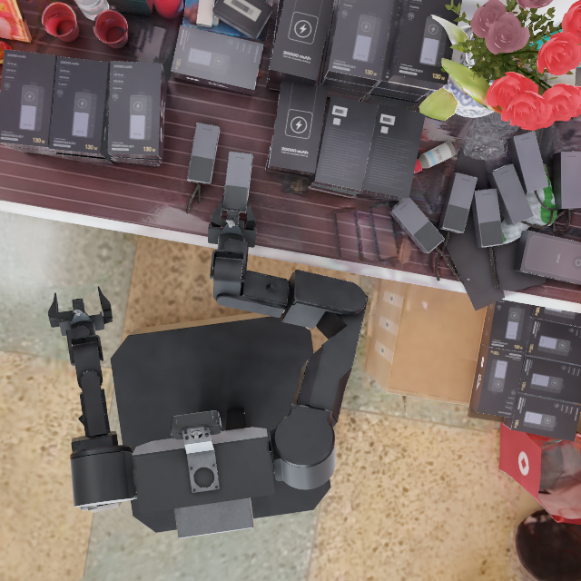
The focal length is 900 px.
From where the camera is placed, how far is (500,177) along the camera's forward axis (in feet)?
6.598

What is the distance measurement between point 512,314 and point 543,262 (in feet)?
1.498

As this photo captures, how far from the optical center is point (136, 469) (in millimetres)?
1711

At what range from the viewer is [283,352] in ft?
8.925

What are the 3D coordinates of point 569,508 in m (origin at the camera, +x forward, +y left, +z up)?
(2.834, -0.877, -0.686)

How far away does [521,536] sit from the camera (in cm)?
293.9

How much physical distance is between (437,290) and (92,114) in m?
1.162

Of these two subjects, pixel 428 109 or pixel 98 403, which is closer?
pixel 428 109

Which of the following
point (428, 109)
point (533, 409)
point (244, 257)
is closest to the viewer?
point (428, 109)

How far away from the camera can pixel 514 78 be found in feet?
5.089

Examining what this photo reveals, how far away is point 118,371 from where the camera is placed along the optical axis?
2.696 m

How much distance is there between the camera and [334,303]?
193.6 cm

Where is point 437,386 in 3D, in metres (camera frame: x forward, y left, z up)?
(2.570, -0.418, -0.273)

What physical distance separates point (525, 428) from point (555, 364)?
196 mm

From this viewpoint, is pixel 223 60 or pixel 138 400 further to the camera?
pixel 138 400

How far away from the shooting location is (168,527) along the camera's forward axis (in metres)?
2.731

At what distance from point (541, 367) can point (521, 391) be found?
87 mm

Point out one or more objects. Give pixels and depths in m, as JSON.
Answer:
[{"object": "low black box", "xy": [239, 61], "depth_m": 1.954}, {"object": "artificial flowers", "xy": [527, 108], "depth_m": 1.554}, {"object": "grey power bank", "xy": [234, 190], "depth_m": 1.952}, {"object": "red cup", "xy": [104, 21], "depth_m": 1.952}]
